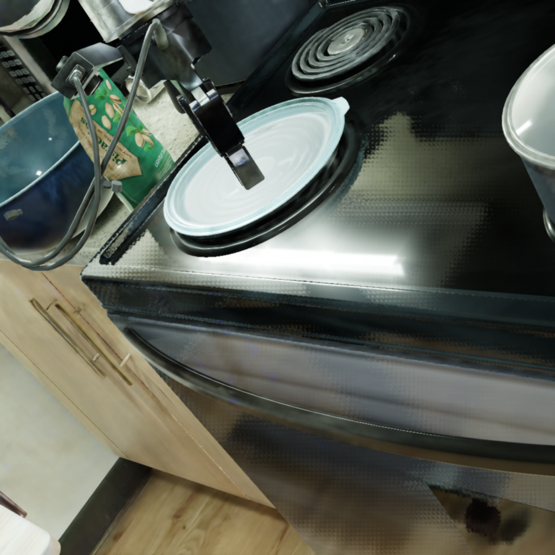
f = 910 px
**What distance separates the point at (27,291) from the camera? A rough figure will do.**
About 1.6 m.

**Camera-to-point at (427,536) range? A rough figure will do.**
About 1.0 m.

**camera to the point at (257,16) distance pls
A rough figure will do.**
About 1.2 m.

**depth of the point at (275,494)
A rough figure will do.**
About 1.2 m.

**Is the point at (459,370) or is the point at (530,320) the farther one from the camera?**
The point at (459,370).

